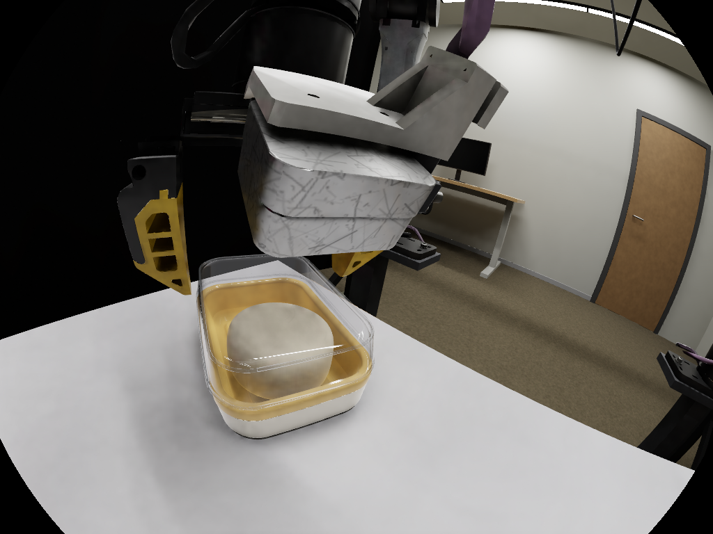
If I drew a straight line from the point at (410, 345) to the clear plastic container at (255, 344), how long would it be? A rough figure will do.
6 inches.
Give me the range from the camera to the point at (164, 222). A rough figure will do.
4 inches.
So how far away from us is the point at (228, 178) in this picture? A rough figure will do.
37 inches.
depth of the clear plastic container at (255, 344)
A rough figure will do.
4 inches.
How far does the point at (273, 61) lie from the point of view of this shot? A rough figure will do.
3 inches.
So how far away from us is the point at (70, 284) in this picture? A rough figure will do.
24 inches.
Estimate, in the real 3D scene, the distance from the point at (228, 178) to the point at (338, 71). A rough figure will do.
40 inches.
